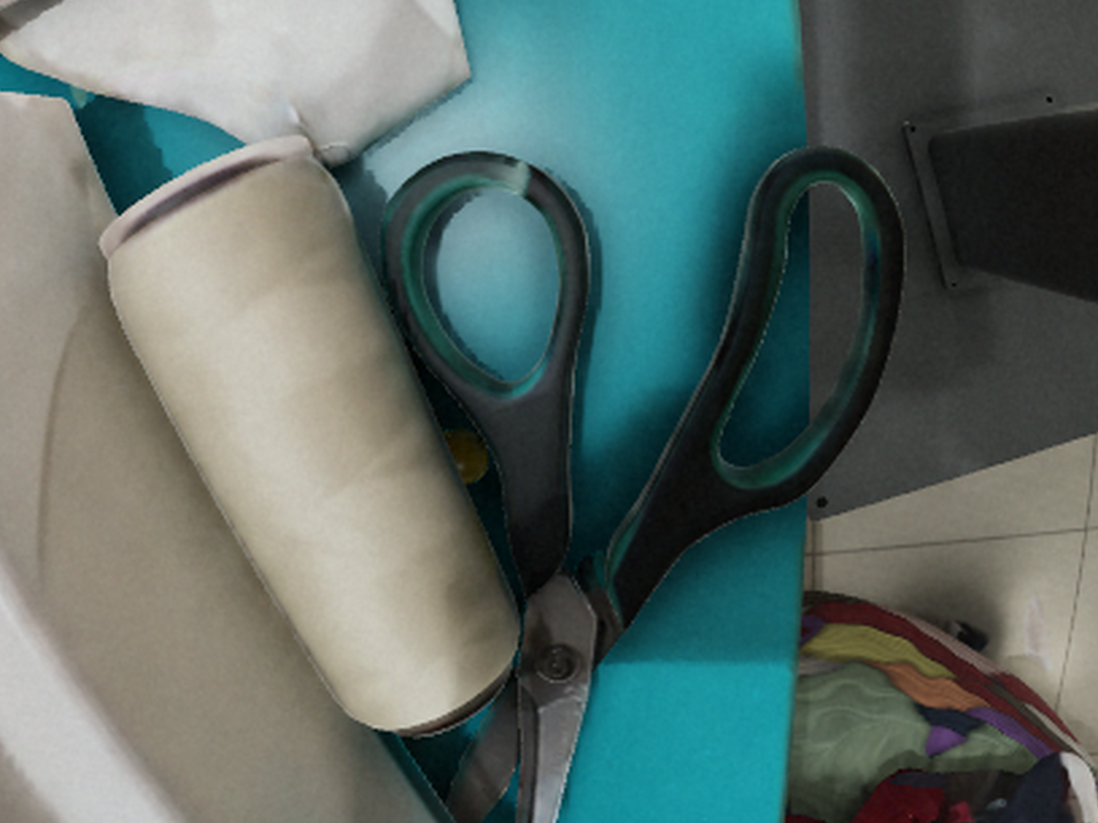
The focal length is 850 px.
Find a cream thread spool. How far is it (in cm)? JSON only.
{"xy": [265, 408], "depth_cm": 15.3}
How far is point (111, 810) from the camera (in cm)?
12.7
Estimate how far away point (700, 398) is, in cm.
18.3
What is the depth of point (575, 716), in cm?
21.8
